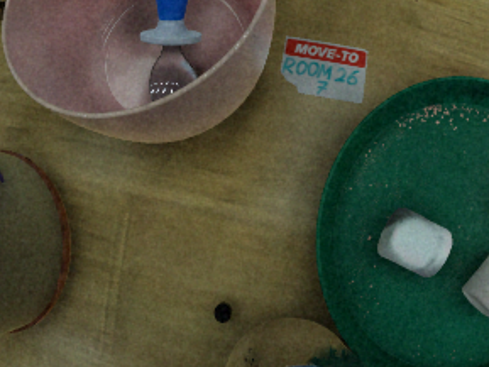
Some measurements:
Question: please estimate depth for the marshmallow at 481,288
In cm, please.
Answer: ~18.8 centimeters

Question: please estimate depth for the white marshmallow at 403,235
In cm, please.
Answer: ~18.5 centimeters

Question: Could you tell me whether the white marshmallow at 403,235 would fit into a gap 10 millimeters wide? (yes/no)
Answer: no

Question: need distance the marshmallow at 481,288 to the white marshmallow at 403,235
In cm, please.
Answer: ~5.6 centimeters

